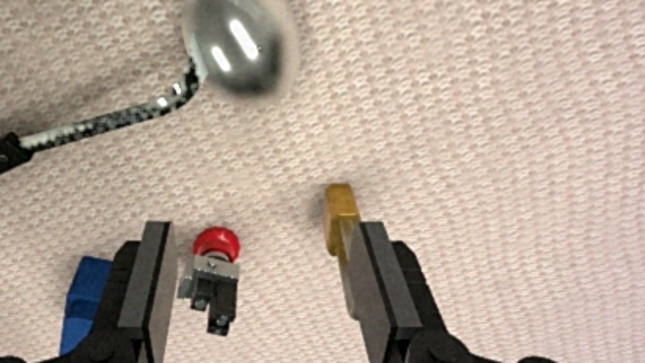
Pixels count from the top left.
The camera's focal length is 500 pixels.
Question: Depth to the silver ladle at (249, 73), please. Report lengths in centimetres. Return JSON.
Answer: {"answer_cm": 24.3}

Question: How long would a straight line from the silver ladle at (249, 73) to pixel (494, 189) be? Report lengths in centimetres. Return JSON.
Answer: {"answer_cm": 18.6}

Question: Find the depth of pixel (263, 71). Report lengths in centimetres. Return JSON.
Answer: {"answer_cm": 24.6}

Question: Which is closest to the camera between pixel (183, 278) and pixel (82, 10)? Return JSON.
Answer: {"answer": "pixel (82, 10)"}

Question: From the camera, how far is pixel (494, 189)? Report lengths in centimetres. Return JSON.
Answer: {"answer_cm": 34.5}

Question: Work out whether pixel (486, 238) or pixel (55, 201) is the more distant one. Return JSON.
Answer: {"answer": "pixel (486, 238)"}

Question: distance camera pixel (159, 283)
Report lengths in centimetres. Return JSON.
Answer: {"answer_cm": 11.3}

